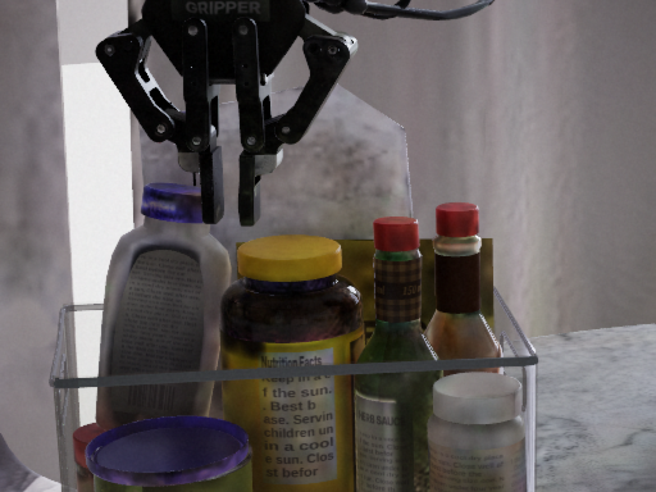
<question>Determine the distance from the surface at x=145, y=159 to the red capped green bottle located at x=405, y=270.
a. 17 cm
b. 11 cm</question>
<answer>a</answer>
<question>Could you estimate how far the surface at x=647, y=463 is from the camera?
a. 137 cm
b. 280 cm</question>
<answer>a</answer>
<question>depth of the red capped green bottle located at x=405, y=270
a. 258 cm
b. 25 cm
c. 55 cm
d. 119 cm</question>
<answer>d</answer>
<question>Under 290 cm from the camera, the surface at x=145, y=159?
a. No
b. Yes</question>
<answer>b</answer>
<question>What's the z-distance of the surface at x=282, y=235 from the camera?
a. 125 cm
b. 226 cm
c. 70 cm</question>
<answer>a</answer>
